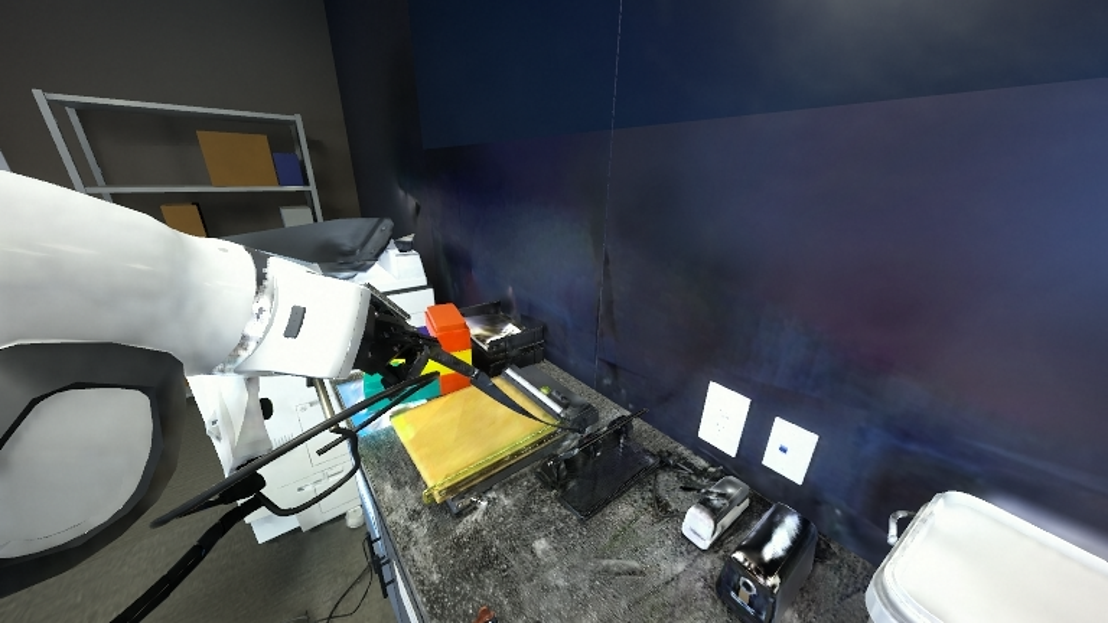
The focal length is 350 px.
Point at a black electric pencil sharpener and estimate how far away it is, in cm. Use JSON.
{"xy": [766, 597], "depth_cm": 48.9}
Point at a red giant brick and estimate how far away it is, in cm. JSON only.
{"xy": [459, 335], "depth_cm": 101.5}
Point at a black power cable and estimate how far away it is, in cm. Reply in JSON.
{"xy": [665, 454], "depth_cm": 82.0}
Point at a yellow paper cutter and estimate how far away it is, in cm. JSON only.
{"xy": [468, 423], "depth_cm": 86.1}
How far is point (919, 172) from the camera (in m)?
0.470
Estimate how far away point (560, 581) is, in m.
0.578
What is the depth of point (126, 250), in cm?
16.5
